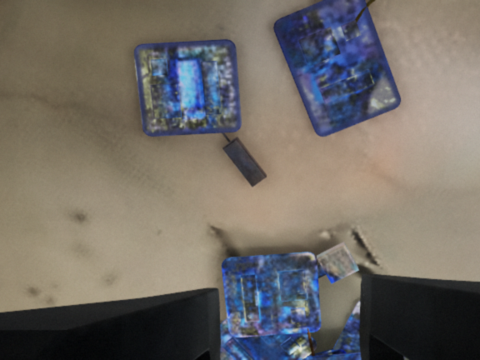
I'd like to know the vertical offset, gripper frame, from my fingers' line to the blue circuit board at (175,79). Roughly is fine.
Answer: up: 0.04 meters
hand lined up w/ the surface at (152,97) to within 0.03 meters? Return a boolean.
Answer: false
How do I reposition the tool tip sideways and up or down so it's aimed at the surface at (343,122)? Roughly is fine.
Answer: right: 0.02 meters, up: 0.02 meters
